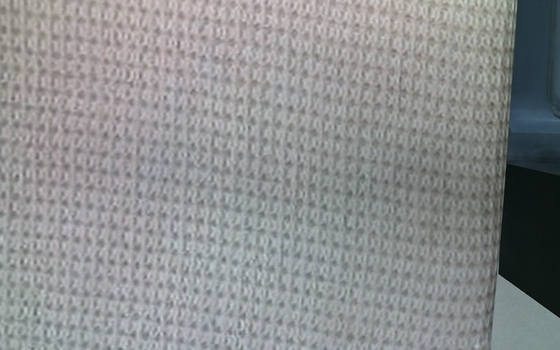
The spot at (123, 101) is at a depth of 16 inches.
Relative to the camera, the spot at (352, 7) sits at a depth of 16 inches.
Along the camera's viewing axis, the spot at (265, 239) is 16 inches out.
Seen from the camera, the spot at (198, 92) lies at a depth of 16 inches.
The camera sees the spot at (451, 155) at a depth of 16 inches.
Measured in 3D, the distance from the spot at (123, 101) to the spot at (451, 155) is 8 inches.
Along the camera's viewing axis, the spot at (193, 291) is 16 inches out.
